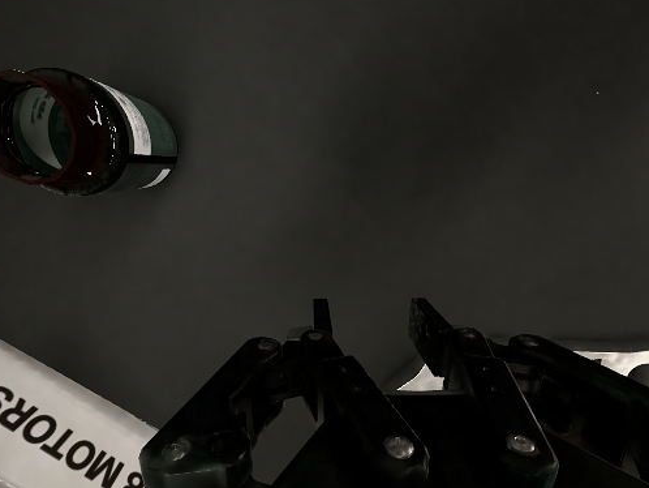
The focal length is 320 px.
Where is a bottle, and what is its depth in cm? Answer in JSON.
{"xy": [48, 128], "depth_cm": 20.2}
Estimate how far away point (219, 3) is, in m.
0.23
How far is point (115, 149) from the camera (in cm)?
17.0
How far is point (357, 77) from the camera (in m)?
0.24
